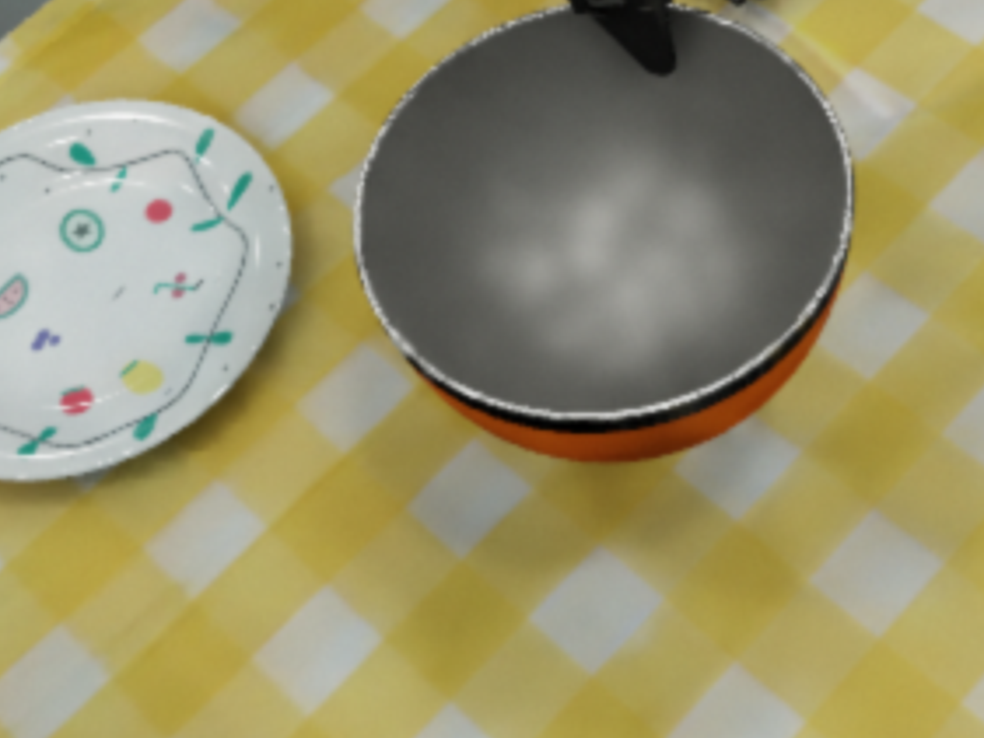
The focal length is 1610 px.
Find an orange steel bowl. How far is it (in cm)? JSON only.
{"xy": [726, 232], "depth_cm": 44.3}
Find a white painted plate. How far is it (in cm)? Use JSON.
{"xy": [50, 243], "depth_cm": 53.7}
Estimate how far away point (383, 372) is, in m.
0.504
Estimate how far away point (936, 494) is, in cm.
46.9
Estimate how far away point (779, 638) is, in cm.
45.1
